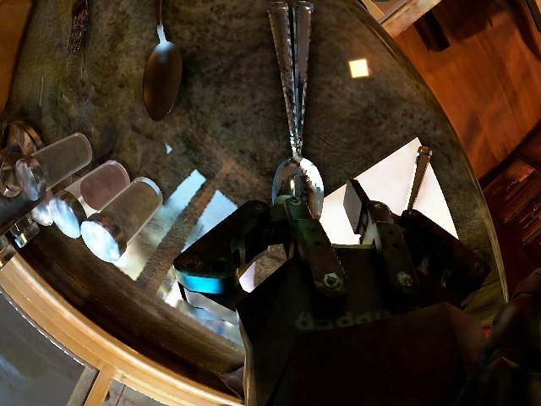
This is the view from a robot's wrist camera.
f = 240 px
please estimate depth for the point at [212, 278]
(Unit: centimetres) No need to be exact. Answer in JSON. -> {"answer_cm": 8}
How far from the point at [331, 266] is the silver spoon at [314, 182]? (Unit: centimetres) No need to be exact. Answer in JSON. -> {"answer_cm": 14}
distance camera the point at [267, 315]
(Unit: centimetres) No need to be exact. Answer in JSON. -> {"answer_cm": 7}
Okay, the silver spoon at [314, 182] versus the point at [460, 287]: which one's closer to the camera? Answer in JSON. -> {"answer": "point at [460, 287]"}
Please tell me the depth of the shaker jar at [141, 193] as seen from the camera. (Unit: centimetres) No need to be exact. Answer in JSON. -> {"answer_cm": 21}
